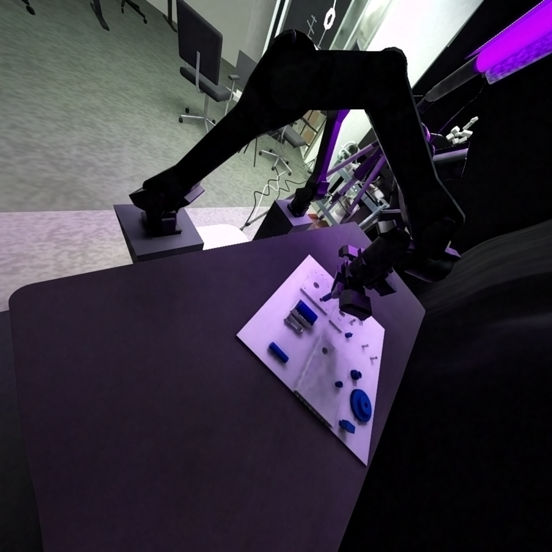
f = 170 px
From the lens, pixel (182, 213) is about 44 cm away.
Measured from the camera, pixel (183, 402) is 26 cm away.
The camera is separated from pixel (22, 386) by 20 cm.
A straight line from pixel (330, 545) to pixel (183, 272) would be 54 cm long.
